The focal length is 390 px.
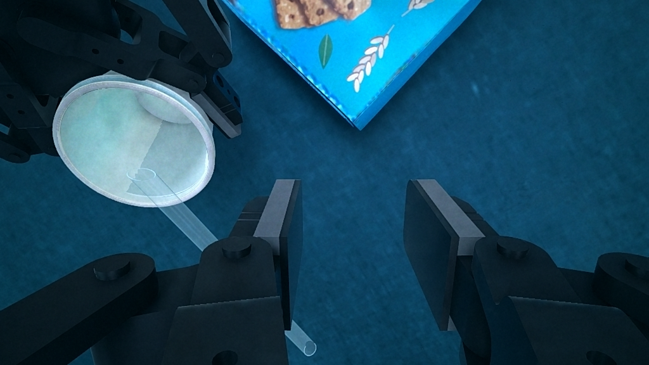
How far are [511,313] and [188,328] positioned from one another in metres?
0.037

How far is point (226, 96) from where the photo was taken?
7.66 inches

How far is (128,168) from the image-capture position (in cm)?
21.7

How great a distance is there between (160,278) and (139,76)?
12.3 cm

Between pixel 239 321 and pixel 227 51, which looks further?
pixel 227 51

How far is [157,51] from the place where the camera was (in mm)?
164

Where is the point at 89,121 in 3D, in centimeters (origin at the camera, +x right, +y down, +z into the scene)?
(-12.1, -3.1, 19.9)

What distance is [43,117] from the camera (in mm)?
172

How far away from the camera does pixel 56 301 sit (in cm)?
5.4

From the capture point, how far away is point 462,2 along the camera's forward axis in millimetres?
207

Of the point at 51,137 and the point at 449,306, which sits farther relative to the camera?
the point at 51,137

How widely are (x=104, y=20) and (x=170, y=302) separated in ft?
0.434

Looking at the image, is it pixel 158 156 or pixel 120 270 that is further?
pixel 158 156

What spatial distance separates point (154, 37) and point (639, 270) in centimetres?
18.0

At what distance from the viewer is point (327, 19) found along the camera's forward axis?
223 mm

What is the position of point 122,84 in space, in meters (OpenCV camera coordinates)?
(-0.085, -0.041, 0.162)

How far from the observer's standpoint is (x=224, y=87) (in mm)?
196

